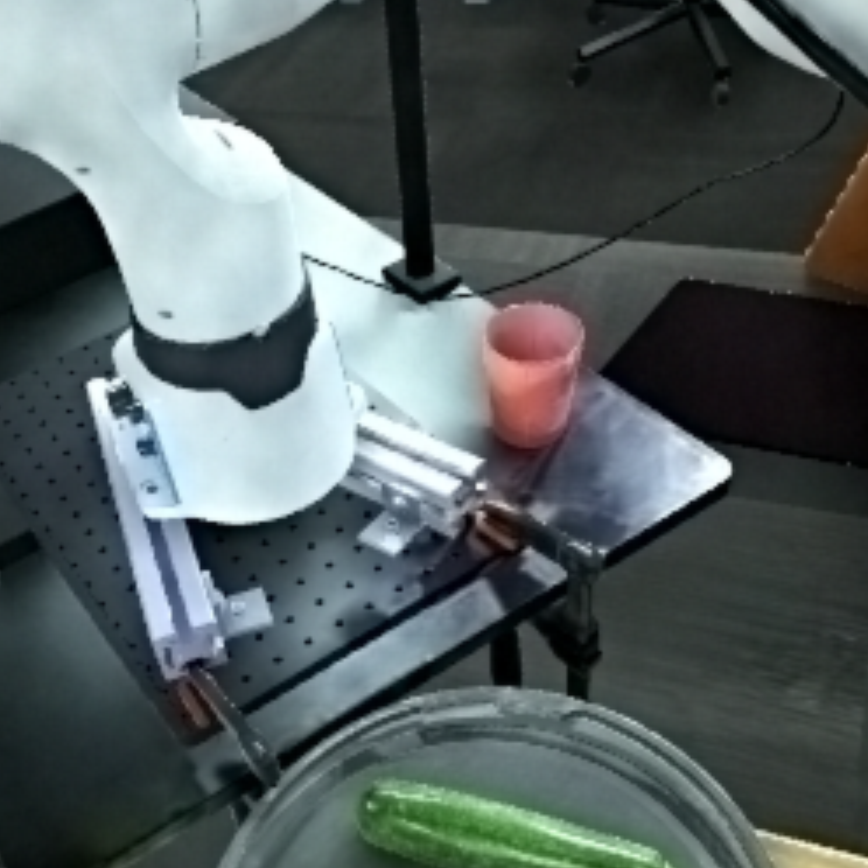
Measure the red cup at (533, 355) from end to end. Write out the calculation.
Physical size ≈ 11.1 cm
Endpoints: (533, 304), (533, 448)
Apparent size = 448 − 304 = 144 px
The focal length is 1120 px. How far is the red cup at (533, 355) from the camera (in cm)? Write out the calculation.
Distance = focal length × physical size ÷ apparent size = 1120 × 11.1 ÷ 144 = 86.3 cm
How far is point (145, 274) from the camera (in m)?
0.654
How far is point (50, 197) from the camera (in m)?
1.099
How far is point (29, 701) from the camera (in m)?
0.789
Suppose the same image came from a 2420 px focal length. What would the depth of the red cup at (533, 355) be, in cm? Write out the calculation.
Distance = focal length × physical size ÷ apparent size = 2420 × 11.1 ÷ 144 = 186.5 cm
